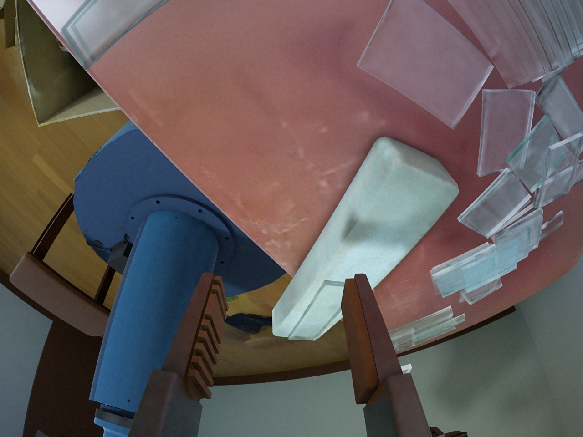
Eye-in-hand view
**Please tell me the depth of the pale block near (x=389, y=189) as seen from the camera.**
11.6 centimetres

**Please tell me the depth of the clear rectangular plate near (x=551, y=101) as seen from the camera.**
9.5 centimetres

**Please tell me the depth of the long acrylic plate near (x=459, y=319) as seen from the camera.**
29.5 centimetres

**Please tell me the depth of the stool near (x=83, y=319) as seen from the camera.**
57.2 centimetres

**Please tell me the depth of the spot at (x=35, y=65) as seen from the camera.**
29.1 centimetres

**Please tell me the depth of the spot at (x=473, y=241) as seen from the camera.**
19.2 centimetres

